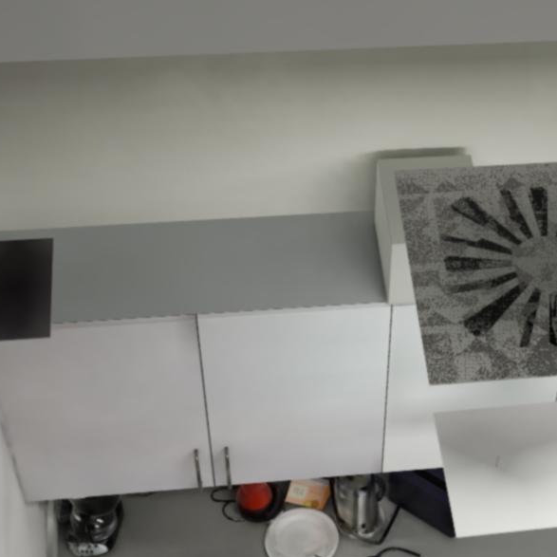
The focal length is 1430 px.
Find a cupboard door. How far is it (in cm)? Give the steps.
Location: (120, 395)
Edge pixels: (2, 415), (205, 402)
Span in the image = √((205 − 2)² + (415 − 402)²) = 203 px
Real span ≈ 51.9 cm
Distance = focal length × real span / span in the image = 1430 × 51.9 / 203 = 365.6 cm
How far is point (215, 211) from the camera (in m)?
3.694
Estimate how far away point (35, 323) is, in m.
2.777
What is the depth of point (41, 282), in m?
2.839
